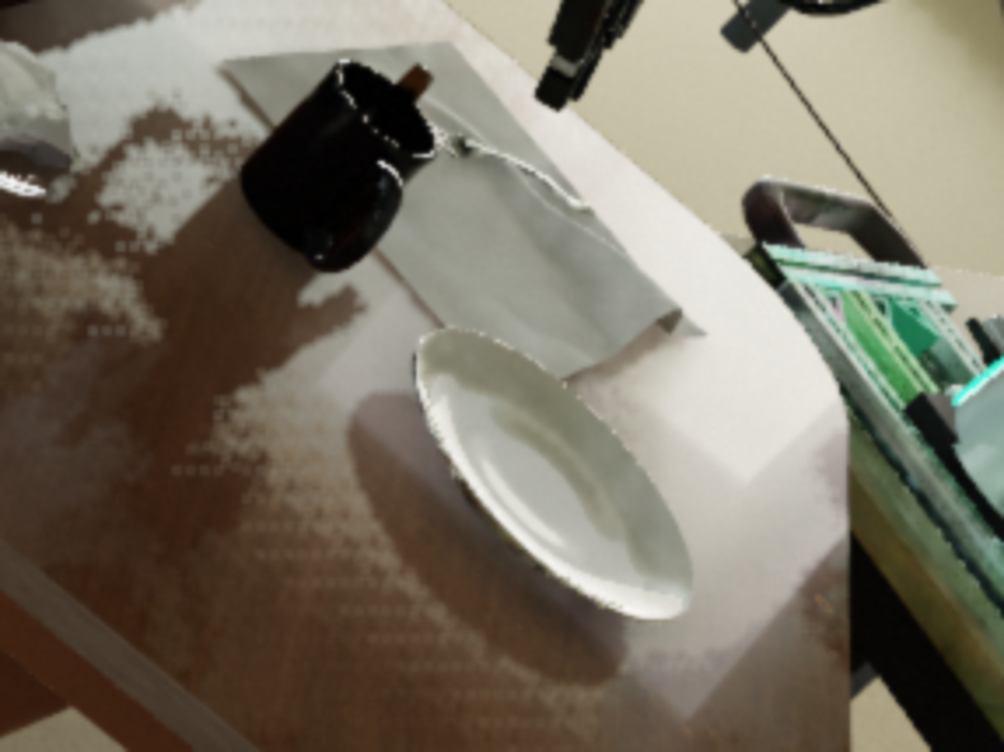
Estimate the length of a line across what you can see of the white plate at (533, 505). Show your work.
Real size ≈ 22.0 cm
Edge pixels: (416, 344), (683, 611)
Apparent size = sqrt((683 - 416)^2 + (611 - 344)^2) = 378 px
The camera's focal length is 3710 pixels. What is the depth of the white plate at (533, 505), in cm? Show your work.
Depth = focal length * real size / apparent size = 3710 * 22.0 / 378 = 215.9 cm
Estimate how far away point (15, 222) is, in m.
2.021
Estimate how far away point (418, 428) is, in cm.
217.6
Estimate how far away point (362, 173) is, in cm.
220.9
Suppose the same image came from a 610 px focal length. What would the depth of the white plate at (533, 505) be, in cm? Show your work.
Depth = focal length * real size / apparent size = 610 * 22.0 / 378 = 35.5 cm
